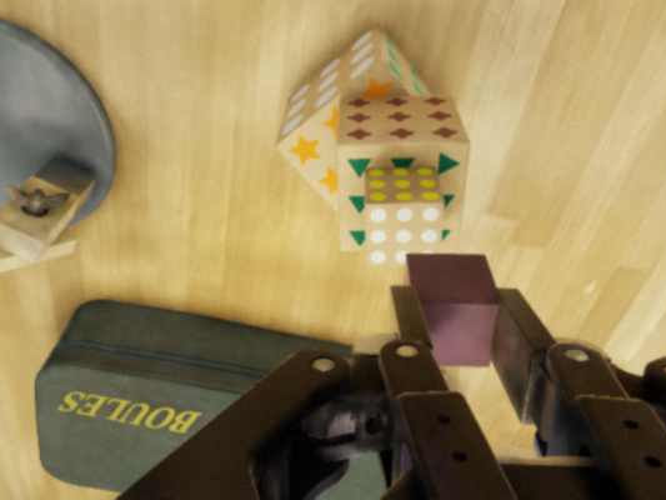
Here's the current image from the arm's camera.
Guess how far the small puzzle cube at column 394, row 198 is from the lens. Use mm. approximately 211mm
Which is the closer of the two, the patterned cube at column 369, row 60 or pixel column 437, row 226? pixel column 437, row 226
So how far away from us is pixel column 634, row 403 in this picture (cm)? approximately 10.0cm
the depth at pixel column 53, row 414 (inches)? approximately 16.4in
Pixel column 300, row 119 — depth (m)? approximately 0.288m
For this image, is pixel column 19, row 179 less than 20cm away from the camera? nope
